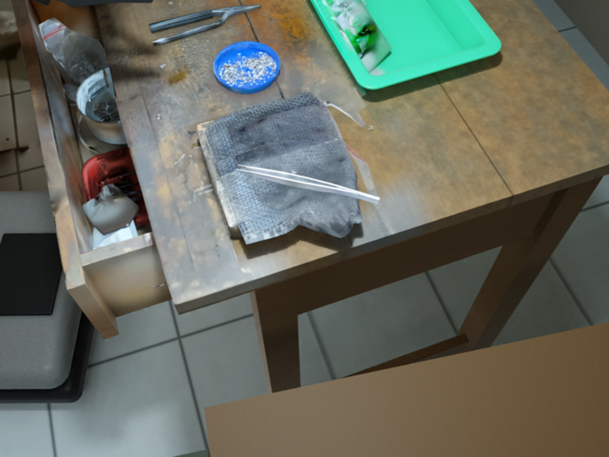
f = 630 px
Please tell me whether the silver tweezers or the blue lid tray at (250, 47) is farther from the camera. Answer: blue lid tray
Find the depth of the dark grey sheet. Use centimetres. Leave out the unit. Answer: 68.3
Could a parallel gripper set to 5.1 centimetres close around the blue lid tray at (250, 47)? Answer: No.
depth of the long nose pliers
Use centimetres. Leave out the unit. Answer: 84.6
